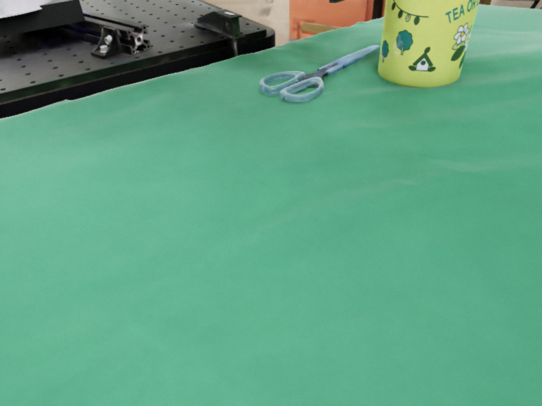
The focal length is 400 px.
The blue scissors at pixel (289, 87) appears at a camera distance of 15.7 inches.
In this image, the depth of the surface at (315, 280) is roughly 8.7 inches.
Measured point to point, the blue scissors at pixel (289, 87) and the surface at (296, 254) are 8.6 inches apart.
In camera coordinates, the surface at (256, 239) has a depth of 9.5 inches.
Measured from the camera, the surface at (242, 242) is 9.4 inches away.
The surface at (536, 120) lies at a distance from the surface at (178, 355) of about 13.1 inches.
The z-distance from the camera to the surface at (536, 120) is 13.3 inches.
The direct distance between the surface at (242, 242) and the surface at (256, 239) works out to 0.3 inches.
